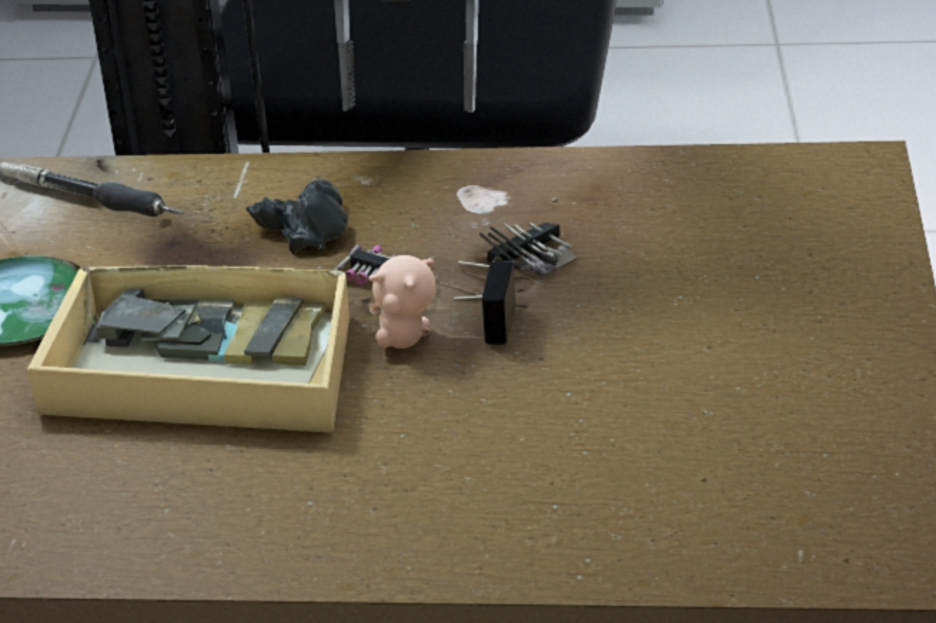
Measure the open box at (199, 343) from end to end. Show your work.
True span ≈ 23.1 cm
Edges: (45, 334), (343, 352)
Apparent span = √((343 − 45)² + (352 − 334)²) = 299 px
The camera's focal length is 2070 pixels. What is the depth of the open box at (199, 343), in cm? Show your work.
Distance = focal length × true span ÷ apparent span = 2070 × 23.1 ÷ 299 = 159.9 cm
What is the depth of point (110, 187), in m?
1.787
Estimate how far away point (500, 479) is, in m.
1.446
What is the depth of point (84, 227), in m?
1.780
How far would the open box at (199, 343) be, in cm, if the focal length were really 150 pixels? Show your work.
Distance = focal length × true span ÷ apparent span = 150 × 23.1 ÷ 299 = 11.6 cm
